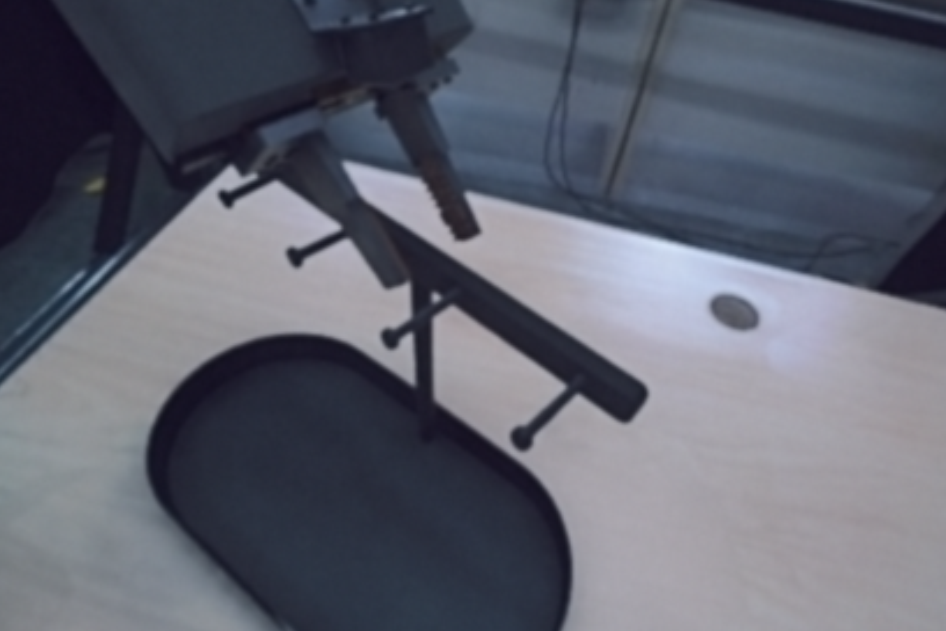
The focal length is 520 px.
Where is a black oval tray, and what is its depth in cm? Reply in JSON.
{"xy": [399, 576], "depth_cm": 32.4}
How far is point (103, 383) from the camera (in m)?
0.384
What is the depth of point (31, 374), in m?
0.382
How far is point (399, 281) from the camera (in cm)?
21.6
